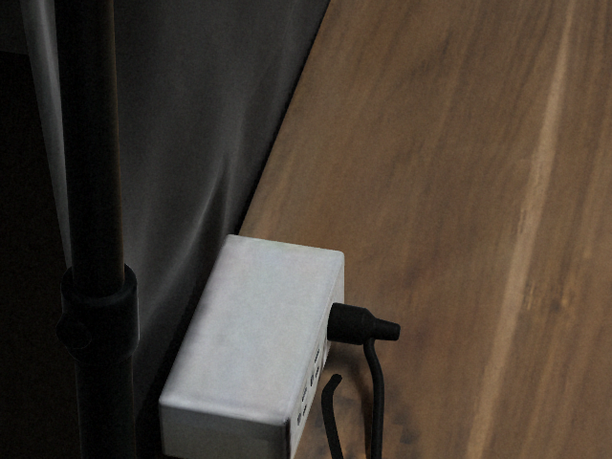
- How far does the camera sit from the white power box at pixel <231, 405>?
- 0.97 m
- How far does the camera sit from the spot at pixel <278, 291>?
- 1.04 m
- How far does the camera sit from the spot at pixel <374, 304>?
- 1.10 m
